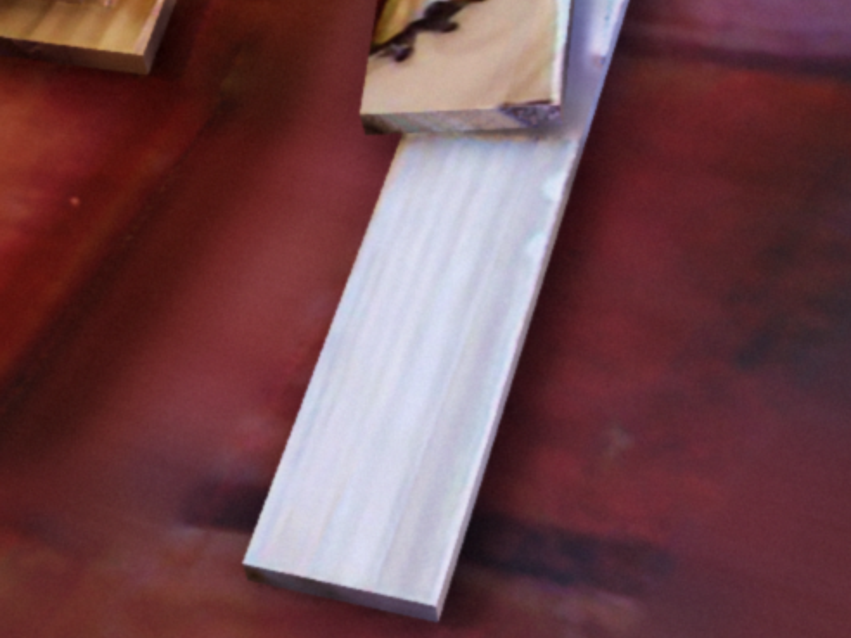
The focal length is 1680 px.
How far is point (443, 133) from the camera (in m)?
0.421
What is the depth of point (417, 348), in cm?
38.0
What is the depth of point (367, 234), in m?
0.399
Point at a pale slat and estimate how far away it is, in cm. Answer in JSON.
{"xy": [379, 382], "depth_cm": 37.3}
